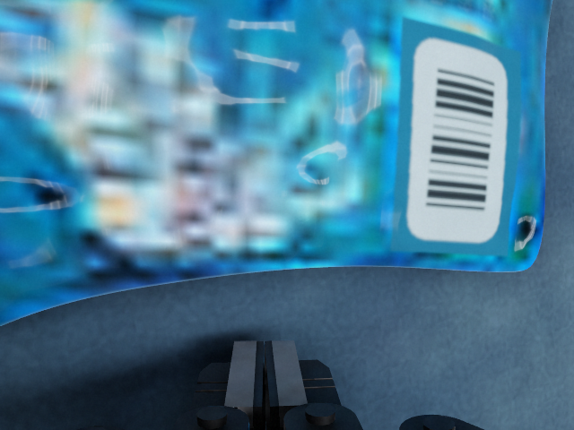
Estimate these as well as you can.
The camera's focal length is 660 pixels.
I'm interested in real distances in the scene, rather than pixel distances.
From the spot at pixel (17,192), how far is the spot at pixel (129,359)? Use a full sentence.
Going straight from the spot at pixel (17,192) to the spot at pixel (129,359) covers 0.053 meters.
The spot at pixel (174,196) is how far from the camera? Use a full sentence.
Measured from the camera, the spot at pixel (174,196) is 0.127 meters away.
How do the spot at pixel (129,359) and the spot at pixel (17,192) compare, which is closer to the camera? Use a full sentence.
In the comparison between the spot at pixel (129,359) and the spot at pixel (17,192), the closer to the camera is the spot at pixel (17,192).
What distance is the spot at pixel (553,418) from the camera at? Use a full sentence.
From the lens, the spot at pixel (553,418) is about 0.211 meters away.
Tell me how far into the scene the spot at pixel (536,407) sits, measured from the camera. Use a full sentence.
The spot at pixel (536,407) appears at a camera distance of 0.208 meters.
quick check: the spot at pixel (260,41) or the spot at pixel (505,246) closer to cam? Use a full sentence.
For the spot at pixel (260,41) versus the spot at pixel (505,246), closer to the camera is the spot at pixel (260,41).
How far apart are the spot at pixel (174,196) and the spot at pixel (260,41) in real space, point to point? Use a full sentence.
A string stretched from the spot at pixel (174,196) to the spot at pixel (260,41) would measure 0.034 meters.
